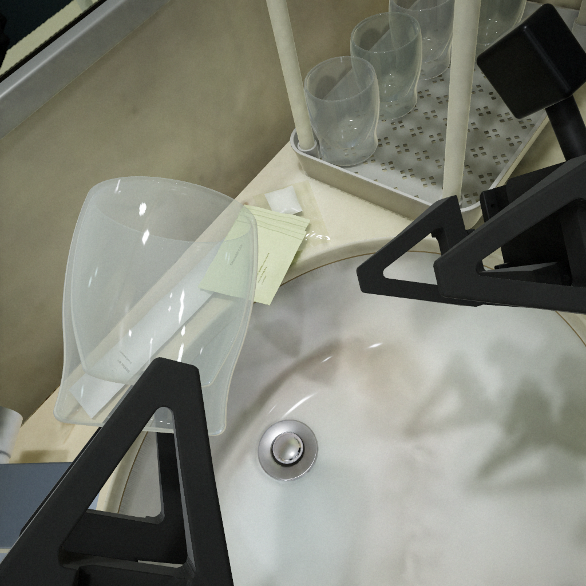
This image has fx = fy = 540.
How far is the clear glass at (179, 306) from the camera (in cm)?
18.6
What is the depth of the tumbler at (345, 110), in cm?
51.0
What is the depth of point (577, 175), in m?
0.206
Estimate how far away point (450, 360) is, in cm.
54.7
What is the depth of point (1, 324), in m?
0.406
